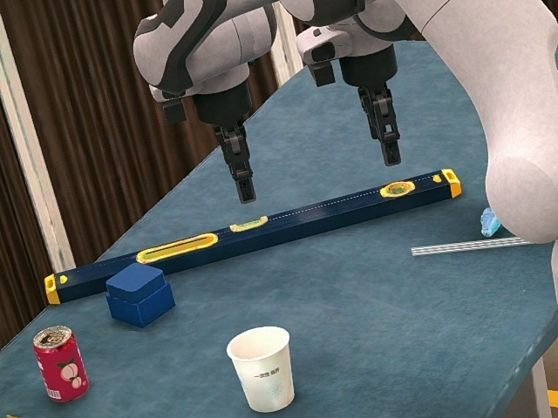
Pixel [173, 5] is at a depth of 2.03 m.
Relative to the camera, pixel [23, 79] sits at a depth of 2.92 m.
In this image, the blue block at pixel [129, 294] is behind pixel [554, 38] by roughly 0.58 m.
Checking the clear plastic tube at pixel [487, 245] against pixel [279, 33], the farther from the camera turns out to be pixel [279, 33].
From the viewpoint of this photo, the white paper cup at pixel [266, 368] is 2.00 m away.
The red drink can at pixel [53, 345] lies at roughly 2.11 m from the camera.
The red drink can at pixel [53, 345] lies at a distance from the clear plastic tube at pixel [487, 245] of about 0.58 m.
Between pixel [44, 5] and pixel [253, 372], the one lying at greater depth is pixel [44, 5].
